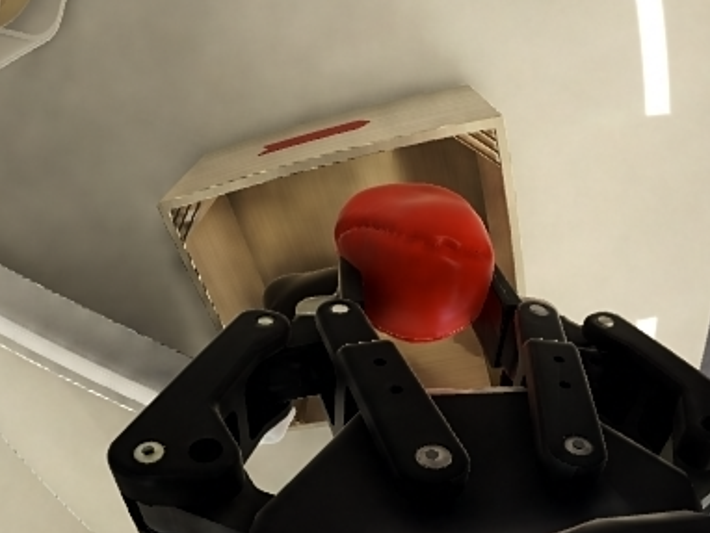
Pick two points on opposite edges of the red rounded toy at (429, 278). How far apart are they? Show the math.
Real size ≈ 5.3 cm
Endpoints: (382, 185), (456, 332)
Size in pixels = √((456 - 382)² + (332 - 185)²) = 165 px
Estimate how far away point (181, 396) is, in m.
0.093
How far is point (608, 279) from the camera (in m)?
0.256
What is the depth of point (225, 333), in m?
0.113
